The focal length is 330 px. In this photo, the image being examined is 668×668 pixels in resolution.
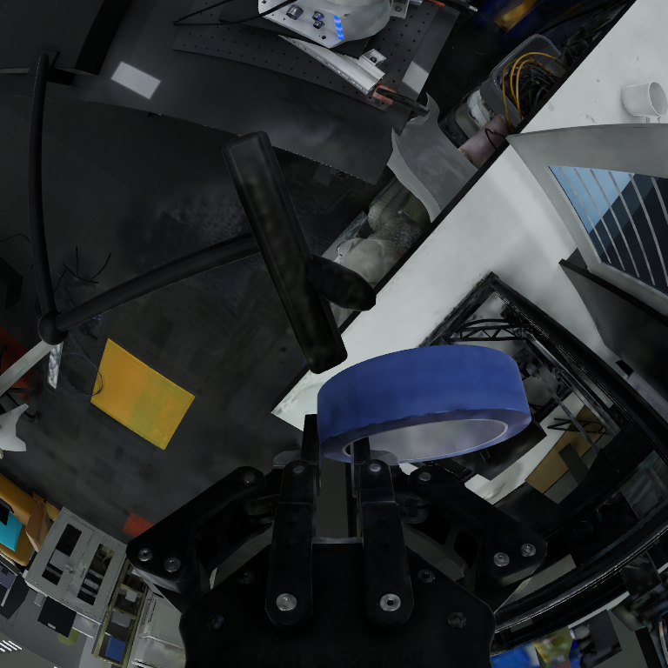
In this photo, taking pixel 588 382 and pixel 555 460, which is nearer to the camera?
pixel 588 382

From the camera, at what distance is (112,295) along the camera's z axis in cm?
33.6

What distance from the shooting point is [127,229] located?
1.31 metres

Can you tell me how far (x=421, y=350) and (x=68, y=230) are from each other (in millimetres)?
1911

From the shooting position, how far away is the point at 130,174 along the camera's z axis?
3.919ft

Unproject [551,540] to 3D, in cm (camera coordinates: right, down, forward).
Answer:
(24.7, 23.5, 27.0)

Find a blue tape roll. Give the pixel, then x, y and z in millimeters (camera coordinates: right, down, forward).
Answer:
[418,398], at (29, 22, 110)

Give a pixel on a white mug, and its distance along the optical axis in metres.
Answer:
[635,108], 0.340 metres

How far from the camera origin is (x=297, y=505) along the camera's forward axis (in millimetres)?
94

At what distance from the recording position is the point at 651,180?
7.01 inches

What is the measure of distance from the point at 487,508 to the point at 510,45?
1.67 m

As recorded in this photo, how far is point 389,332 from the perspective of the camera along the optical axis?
0.59 meters

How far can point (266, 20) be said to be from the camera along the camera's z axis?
376 millimetres

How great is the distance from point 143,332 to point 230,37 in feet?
4.92

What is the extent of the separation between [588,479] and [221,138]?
4.978 feet

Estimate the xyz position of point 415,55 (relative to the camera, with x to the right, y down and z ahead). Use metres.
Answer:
(0.152, -0.521, 0.455)

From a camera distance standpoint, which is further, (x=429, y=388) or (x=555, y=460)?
(x=555, y=460)

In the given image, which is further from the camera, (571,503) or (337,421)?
(571,503)

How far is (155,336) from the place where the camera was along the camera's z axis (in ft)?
5.15
